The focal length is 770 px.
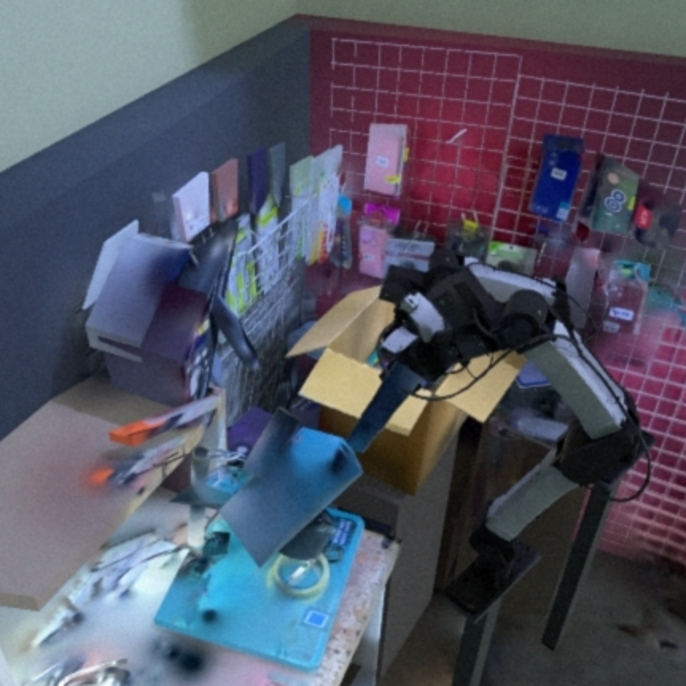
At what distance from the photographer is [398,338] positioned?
156.4 cm

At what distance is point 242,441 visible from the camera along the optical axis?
1.731m

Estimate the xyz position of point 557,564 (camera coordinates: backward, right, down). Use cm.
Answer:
(-210.2, 57.5, 59.5)

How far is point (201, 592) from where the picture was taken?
124.1 centimetres

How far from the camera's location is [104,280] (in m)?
1.219

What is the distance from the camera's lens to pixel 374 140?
1892 mm

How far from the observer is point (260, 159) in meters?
1.566

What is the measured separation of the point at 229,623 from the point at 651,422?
4.643 ft

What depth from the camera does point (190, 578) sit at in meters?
1.262

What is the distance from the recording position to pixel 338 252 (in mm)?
2067

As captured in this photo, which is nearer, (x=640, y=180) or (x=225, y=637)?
(x=225, y=637)

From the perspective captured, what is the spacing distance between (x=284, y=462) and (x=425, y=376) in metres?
0.265

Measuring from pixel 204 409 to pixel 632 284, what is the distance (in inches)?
45.42

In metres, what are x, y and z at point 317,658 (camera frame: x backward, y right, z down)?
(-1.162, -0.039, 0.481)

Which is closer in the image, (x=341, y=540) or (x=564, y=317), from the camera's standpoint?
(x=341, y=540)

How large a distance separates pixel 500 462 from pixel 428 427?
50.4 centimetres

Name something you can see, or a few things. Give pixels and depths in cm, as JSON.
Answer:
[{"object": "dark blue-grey panel", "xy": [290, 521], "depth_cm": 108.1}]
